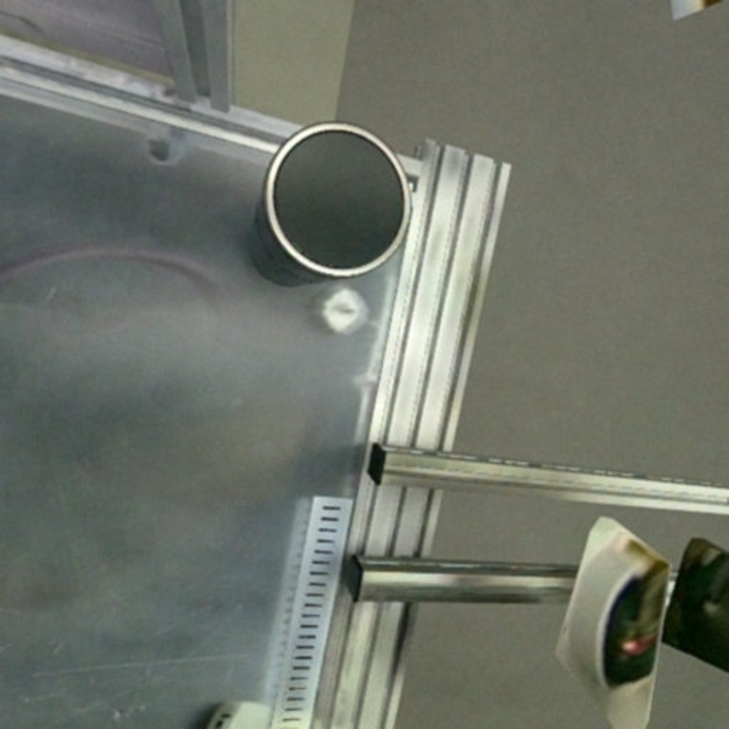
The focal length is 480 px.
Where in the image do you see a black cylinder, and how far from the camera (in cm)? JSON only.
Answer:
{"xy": [296, 229], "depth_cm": 21.1}

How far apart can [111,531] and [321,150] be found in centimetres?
36.5

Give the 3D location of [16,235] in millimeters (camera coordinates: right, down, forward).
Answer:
(-261, -97, 364)

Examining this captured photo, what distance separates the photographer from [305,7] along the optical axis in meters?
1.097

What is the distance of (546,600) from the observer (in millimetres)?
499

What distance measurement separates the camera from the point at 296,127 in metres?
0.407

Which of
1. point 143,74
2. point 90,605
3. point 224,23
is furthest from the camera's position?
point 143,74

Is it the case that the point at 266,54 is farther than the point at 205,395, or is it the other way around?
the point at 266,54

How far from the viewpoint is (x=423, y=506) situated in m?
0.497

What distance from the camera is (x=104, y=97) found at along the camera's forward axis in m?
0.380

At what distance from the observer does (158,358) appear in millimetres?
402

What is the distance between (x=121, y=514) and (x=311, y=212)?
0.332 meters

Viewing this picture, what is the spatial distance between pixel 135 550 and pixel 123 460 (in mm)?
81

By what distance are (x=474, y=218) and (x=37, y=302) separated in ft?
1.240

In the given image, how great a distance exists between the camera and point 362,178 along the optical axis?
0.708 feet

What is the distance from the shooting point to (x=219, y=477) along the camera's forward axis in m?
0.428

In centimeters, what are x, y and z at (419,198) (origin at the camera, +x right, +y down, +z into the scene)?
(5.0, -15.2, 44.3)

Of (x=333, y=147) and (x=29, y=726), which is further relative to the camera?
(x=29, y=726)
